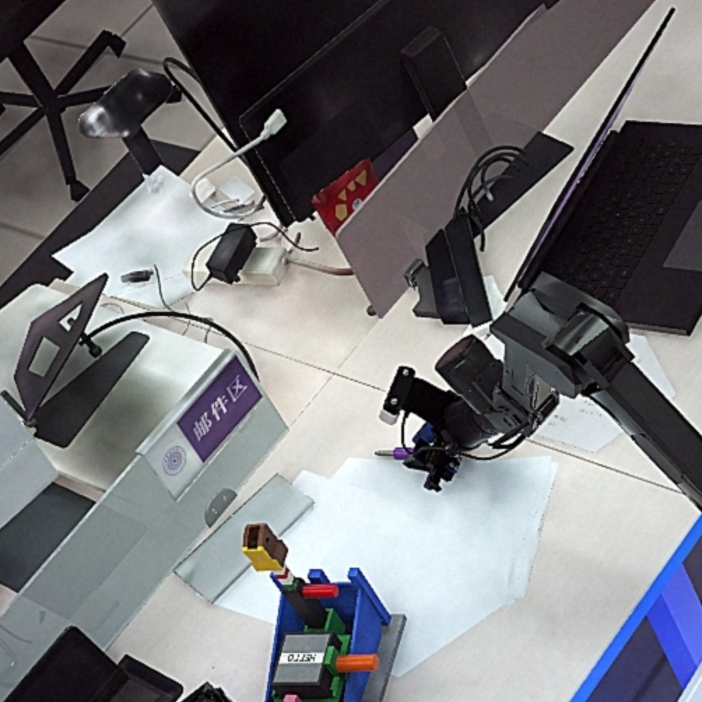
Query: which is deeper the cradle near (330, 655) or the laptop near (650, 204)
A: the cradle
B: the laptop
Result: B: the laptop
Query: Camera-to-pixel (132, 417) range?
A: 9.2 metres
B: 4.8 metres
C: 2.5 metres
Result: C: 2.5 metres
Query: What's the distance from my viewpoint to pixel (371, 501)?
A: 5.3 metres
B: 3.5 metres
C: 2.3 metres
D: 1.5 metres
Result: C: 2.3 metres
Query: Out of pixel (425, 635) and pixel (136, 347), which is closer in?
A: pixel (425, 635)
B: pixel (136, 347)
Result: A: pixel (425, 635)
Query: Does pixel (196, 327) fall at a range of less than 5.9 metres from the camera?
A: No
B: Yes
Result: B: Yes
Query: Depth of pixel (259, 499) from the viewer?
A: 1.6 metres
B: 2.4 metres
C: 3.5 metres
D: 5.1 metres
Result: B: 2.4 metres
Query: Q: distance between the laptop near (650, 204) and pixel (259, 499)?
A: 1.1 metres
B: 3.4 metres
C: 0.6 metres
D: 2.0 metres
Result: C: 0.6 metres
